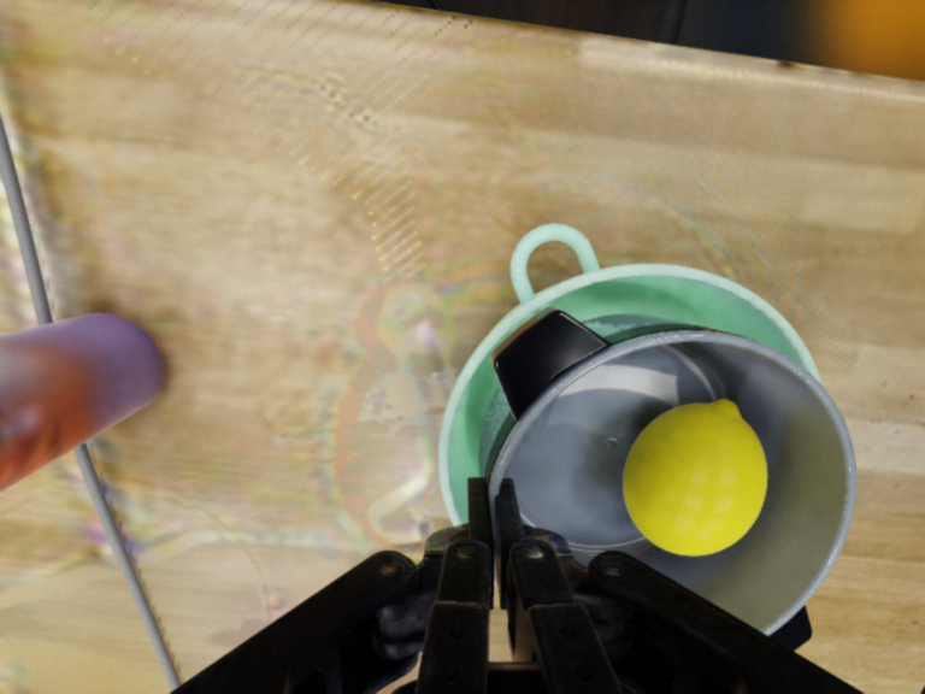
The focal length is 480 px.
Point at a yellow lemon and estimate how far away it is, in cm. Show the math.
Pixel: (710, 466)
Endpoints: (628, 513), (762, 447)
Span in pixels = sqrt((762 - 628)^2 + (513 - 447)^2) = 149 px
True span ≈ 5.4 cm
Depth = focal length * true span / span in pixels = 480 * 5.4 / 149 = 17.4 cm
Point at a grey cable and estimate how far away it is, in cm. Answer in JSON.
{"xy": [94, 480], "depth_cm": 24.8}
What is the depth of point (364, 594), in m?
0.107
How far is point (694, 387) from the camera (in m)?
0.210
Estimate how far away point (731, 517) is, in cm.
16.8
